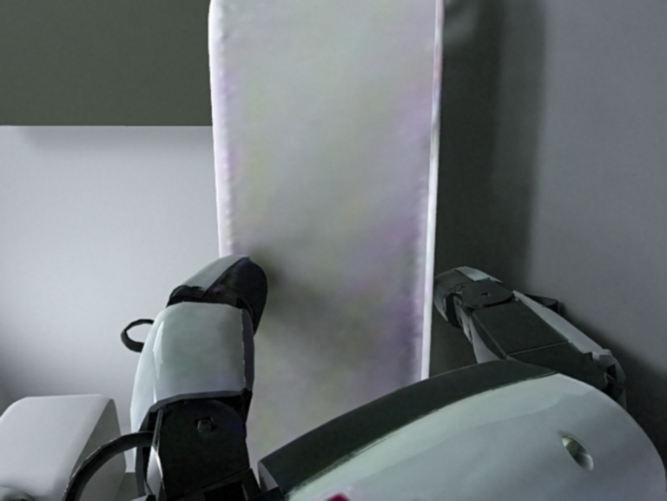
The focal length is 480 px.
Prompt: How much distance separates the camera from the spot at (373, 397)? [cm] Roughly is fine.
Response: Approx. 20 cm.

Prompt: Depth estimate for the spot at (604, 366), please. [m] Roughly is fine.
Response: Approx. 0.11 m.

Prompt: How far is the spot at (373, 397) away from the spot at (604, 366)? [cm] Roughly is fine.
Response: Approx. 11 cm.

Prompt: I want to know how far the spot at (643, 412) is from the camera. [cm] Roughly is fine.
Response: Approx. 12 cm.

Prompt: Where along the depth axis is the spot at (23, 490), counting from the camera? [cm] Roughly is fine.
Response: Approx. 53 cm.

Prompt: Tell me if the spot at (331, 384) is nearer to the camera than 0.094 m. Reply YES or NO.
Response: NO.

